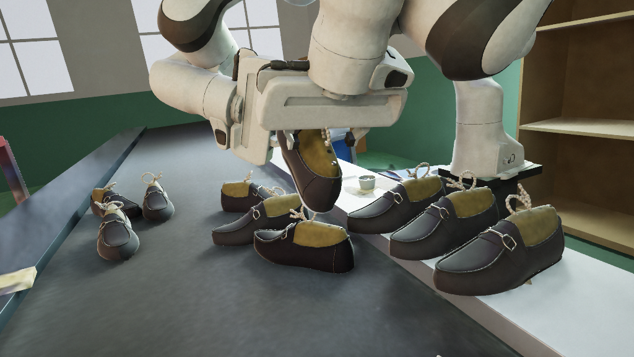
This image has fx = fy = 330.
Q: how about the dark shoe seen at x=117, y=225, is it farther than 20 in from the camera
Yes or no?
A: yes
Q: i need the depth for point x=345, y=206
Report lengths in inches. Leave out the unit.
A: 32.3
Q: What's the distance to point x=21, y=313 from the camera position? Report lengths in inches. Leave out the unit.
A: 23.7
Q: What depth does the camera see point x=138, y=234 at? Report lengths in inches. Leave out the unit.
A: 35.1
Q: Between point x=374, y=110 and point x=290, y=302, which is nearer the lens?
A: point x=374, y=110
